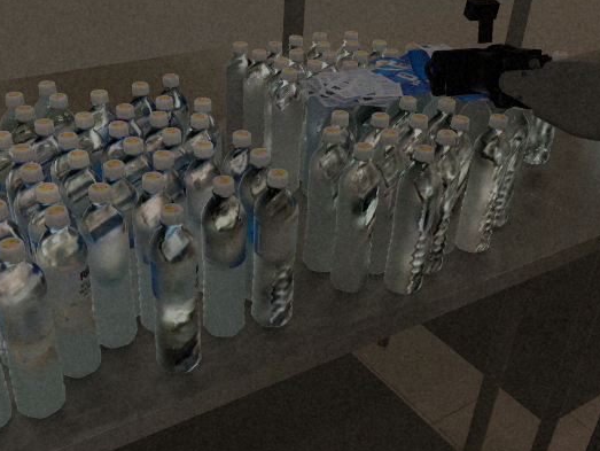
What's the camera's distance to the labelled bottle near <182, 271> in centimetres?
The depth is 85.3 cm.
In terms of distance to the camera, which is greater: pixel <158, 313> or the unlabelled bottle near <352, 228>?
Looks like the unlabelled bottle near <352, 228>.
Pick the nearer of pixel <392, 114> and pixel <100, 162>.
Pixel <100, 162>, it seems.
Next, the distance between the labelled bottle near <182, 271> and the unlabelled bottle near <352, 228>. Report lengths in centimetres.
About 31.0 cm, straight-line.
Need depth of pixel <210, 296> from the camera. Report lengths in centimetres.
I'd estimate 97.8 cm.
